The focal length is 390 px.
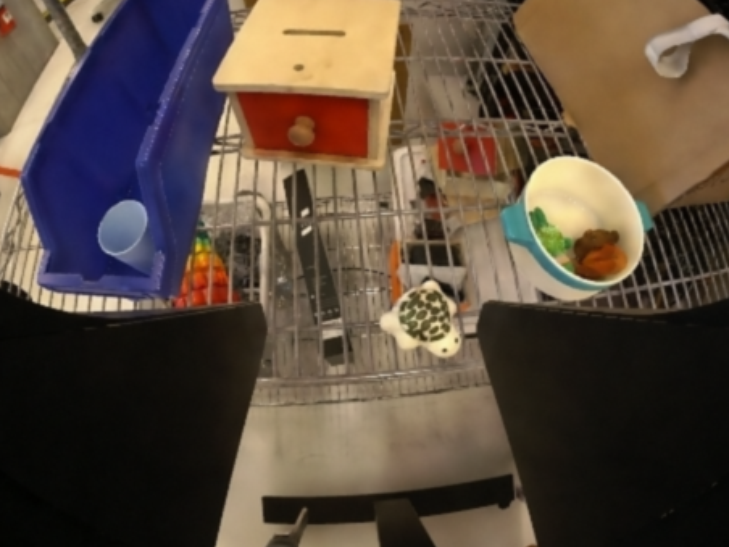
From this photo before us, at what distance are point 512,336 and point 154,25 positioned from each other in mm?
526

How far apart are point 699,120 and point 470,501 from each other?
89.2 centimetres

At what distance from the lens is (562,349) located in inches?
2.43

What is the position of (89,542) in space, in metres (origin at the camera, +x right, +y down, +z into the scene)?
(-0.031, 0.032, 0.030)

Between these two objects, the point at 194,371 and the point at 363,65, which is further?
the point at 363,65

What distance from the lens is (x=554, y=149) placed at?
0.783m

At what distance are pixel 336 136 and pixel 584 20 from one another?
35.8cm

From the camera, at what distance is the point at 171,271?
26.9 cm

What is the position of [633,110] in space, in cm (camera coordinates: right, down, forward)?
(30.0, -17.4, 33.4)

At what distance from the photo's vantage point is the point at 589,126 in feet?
1.276

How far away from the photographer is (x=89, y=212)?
0.310m

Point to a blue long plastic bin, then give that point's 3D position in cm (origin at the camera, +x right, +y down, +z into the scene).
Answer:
[157, 37], at (-26.8, -29.9, 38.7)

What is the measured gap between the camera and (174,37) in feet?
1.297

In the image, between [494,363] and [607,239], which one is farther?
[607,239]

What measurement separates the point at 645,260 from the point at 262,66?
2.876ft

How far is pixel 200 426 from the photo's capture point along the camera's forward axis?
63 millimetres

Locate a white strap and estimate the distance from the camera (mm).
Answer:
(716, 23), 197 mm

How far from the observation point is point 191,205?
1.089 feet

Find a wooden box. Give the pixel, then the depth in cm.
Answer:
(333,45), 29.4 cm

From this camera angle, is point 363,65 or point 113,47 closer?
point 363,65
